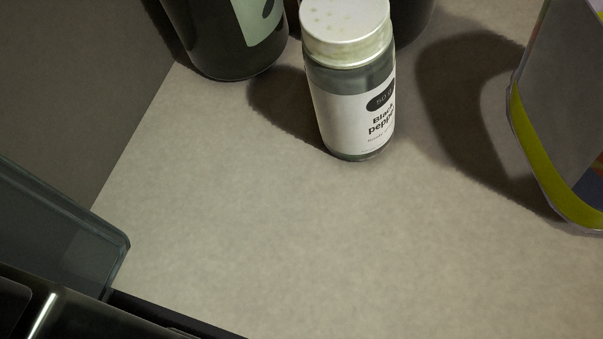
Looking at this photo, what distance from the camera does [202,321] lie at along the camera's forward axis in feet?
0.858

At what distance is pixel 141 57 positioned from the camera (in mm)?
314

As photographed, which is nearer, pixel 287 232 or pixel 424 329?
pixel 424 329

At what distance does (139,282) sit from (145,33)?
15.9 cm

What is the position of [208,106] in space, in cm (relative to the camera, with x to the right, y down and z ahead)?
(-6.3, -4.3, 32.6)

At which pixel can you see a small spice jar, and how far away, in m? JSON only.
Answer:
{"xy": [354, 97], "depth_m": 0.231}

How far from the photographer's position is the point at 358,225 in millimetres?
271

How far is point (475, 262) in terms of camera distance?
25.2cm

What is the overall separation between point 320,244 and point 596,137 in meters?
0.143

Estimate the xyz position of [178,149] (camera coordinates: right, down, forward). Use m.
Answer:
(-0.080, -0.013, 0.314)

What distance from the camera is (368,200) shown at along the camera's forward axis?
277 mm

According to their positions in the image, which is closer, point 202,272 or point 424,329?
point 424,329

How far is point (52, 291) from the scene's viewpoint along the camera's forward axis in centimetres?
13.0

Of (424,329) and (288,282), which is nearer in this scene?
(424,329)

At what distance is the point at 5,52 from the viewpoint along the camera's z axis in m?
0.223

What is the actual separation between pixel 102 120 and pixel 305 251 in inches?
5.83

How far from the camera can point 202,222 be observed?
11.29 inches

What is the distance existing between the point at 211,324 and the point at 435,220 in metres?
0.135
